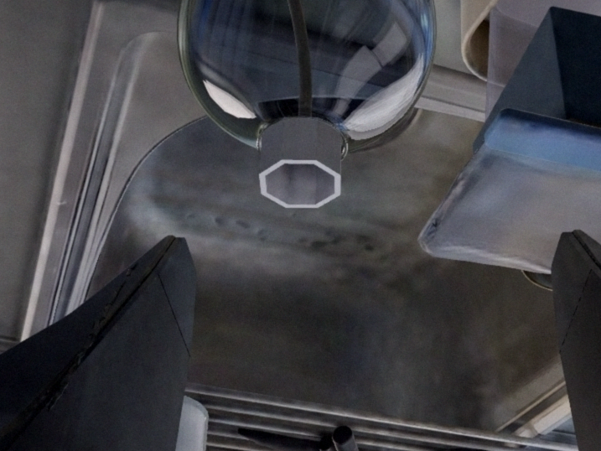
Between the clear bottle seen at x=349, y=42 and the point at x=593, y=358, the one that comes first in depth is the point at x=593, y=358.
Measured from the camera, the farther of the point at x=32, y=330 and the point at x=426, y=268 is the point at x=426, y=268.
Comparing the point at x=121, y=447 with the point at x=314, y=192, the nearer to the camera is the point at x=121, y=447.
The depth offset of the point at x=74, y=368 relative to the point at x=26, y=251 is -0.385 meters.
